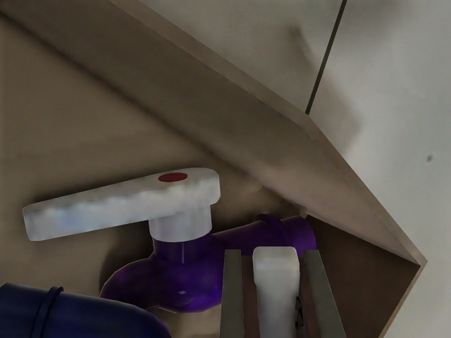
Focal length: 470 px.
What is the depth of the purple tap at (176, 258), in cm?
15.8
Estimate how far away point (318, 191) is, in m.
0.153
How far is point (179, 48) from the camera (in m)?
0.101
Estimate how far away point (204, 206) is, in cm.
15.5
